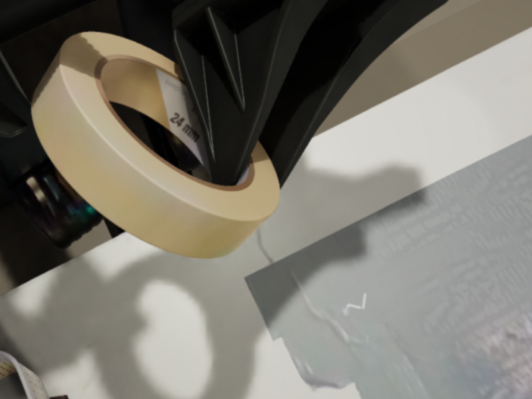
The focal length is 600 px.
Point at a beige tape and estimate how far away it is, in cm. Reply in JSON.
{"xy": [100, 168], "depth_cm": 20.8}
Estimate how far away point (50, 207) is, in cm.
66.5
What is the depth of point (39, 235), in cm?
123.2
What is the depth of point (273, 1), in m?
0.26
